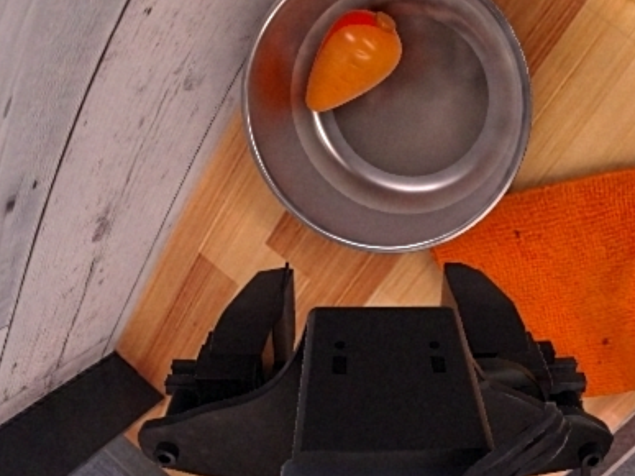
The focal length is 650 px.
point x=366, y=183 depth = 30.5 centimeters
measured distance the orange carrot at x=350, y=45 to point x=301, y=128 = 5.6 centimeters
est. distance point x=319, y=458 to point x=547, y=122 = 22.5 centimeters
